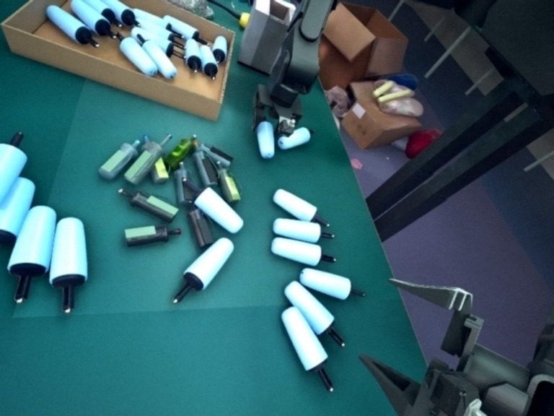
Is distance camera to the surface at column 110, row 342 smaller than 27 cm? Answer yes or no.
no
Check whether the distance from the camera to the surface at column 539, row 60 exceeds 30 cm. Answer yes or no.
yes
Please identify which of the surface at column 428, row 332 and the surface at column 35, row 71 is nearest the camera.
The closer one is the surface at column 35, row 71.
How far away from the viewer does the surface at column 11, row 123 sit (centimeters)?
I'd say 48.6 cm.
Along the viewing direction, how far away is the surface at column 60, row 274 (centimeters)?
About 36.5 cm from the camera.
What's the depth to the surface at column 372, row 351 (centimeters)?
Looks like 53.3 cm.
